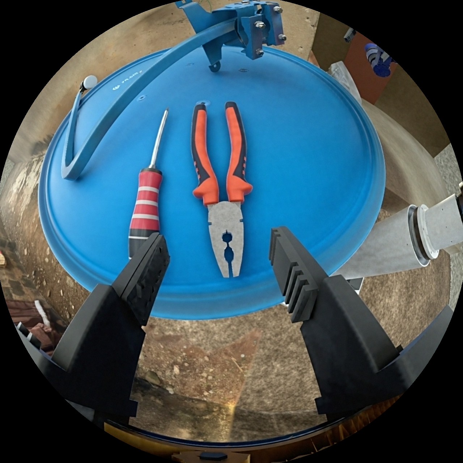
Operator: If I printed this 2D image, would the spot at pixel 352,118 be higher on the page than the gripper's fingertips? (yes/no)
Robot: yes
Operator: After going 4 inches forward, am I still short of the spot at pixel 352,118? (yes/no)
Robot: yes
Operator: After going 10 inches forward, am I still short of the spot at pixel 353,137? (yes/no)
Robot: no
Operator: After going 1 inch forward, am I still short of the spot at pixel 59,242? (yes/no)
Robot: yes
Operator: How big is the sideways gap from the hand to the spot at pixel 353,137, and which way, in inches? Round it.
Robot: right 8 inches
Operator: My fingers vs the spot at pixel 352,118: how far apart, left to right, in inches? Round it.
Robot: right 10 inches
